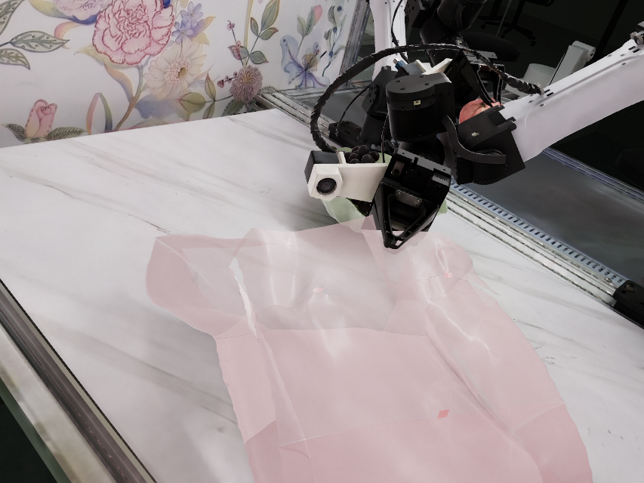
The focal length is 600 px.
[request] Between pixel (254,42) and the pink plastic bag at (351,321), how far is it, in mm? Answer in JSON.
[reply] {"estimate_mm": 905}
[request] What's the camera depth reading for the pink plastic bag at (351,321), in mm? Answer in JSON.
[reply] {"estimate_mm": 516}
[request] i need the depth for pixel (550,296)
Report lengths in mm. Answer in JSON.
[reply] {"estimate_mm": 914}
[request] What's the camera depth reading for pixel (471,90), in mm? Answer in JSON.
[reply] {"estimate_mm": 927}
